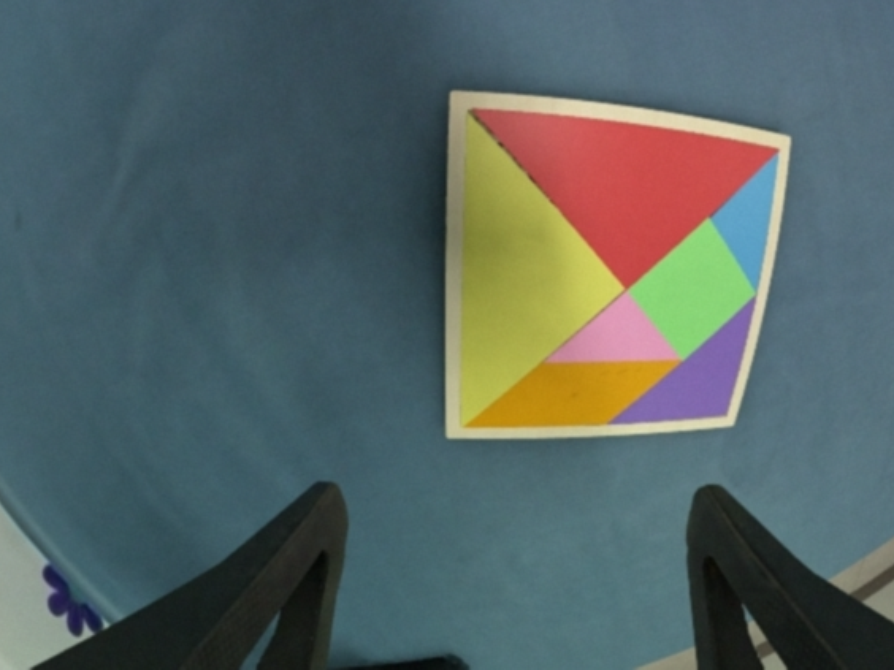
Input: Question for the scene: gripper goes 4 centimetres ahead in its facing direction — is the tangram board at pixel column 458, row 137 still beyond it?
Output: Yes
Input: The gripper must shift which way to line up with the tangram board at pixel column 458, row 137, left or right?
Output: That's left.
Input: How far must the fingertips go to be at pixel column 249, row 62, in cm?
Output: approx 16.5 centimetres
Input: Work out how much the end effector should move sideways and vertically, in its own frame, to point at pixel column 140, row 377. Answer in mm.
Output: It's 171 millimetres left and 33 millimetres down.
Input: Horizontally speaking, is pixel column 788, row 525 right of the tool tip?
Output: Yes
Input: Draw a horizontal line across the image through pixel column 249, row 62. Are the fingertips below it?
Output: Yes.
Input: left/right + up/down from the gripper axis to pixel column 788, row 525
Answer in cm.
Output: It's 18.0 centimetres right and 16.5 centimetres down.
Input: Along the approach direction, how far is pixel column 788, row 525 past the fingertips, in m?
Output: Roughly 0.093 metres.
